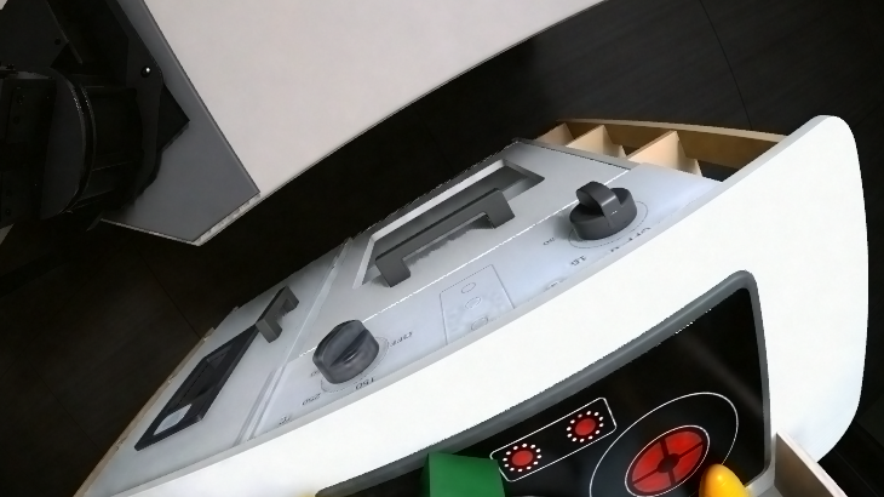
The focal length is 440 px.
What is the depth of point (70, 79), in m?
0.199
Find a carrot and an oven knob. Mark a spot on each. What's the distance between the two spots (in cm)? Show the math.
Carrot: pixel (717, 489), depth ~ 19.7 cm
Oven knob: pixel (336, 353), depth ~ 25.8 cm
Offset in the image plane ~ 25.0 cm
Depth offset = 25.8 - 19.7 = 6.1 cm
Straight-line distance = sqrt(offset in the image plane**2 + depth offset**2) = sqrt(25.0**2 + 6.1**2) = 25.7 cm
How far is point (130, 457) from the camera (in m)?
0.347
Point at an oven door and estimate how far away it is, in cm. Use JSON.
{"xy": [426, 255], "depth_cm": 39.0}
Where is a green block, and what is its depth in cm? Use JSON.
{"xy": [468, 486], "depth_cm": 18.9}
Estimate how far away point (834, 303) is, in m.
0.185
